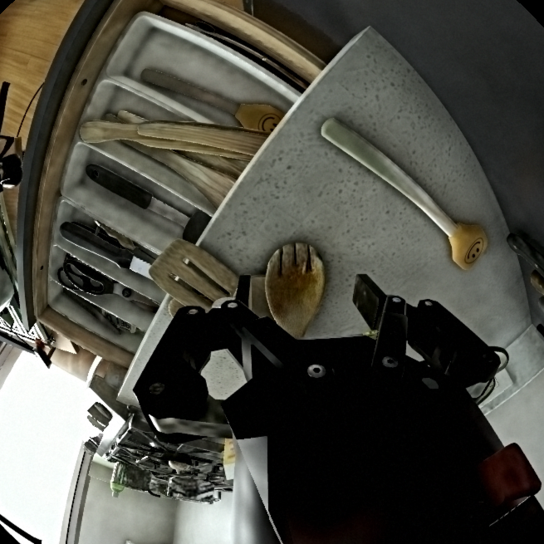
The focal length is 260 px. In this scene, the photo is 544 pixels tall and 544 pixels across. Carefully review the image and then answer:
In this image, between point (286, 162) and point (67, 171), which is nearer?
point (286, 162)

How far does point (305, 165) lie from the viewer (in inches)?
7.43

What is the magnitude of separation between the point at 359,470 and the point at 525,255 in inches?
11.91

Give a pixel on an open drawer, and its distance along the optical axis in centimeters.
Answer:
(76,74), 16.4 centimeters

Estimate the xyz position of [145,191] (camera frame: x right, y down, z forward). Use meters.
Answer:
(-0.184, -0.119, 0.331)

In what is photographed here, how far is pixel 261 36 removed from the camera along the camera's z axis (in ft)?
0.62

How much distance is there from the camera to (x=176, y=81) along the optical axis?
0.25m

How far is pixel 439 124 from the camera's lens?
163 mm

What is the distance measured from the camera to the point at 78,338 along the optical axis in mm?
422

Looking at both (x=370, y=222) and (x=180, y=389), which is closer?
(x=180, y=389)

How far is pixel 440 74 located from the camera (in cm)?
11.7

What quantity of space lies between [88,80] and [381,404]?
38.0 cm

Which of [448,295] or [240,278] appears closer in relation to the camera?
[240,278]

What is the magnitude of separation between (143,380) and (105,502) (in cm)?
194.2

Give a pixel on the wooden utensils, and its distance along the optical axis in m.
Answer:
(105, 129), 0.240 m

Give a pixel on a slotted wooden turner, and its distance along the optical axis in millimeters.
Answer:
(159, 272), 214 millimeters

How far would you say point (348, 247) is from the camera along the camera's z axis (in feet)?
0.77

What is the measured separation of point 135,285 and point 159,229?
10.7cm

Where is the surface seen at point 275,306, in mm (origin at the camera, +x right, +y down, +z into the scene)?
(3, 34, 247)

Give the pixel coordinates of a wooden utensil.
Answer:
(296,311)

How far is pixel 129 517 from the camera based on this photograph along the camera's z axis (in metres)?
0.91
